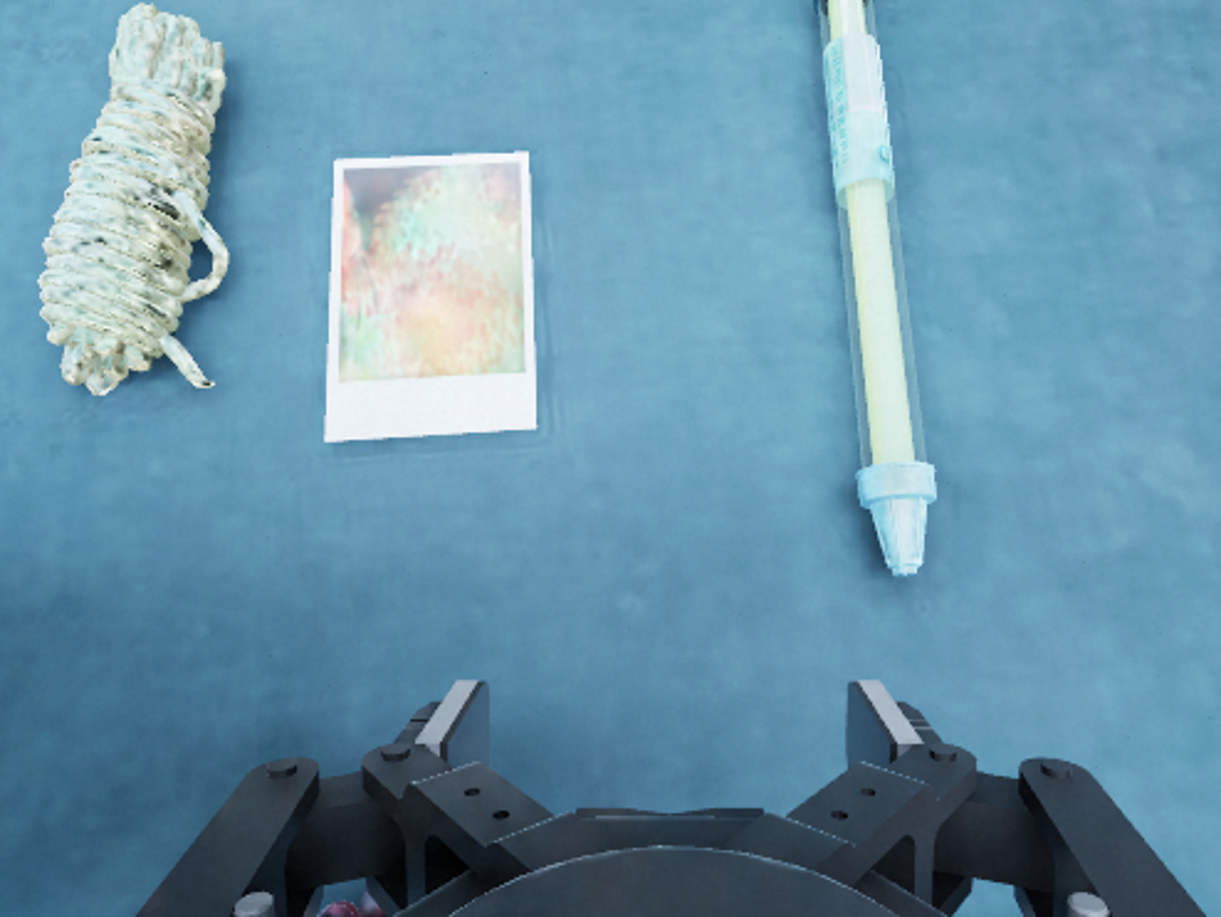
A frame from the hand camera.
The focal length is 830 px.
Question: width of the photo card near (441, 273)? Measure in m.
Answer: I'd say 0.091 m.

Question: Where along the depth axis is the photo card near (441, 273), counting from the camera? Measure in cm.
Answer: The photo card near (441, 273) sits about 38.0 cm away.

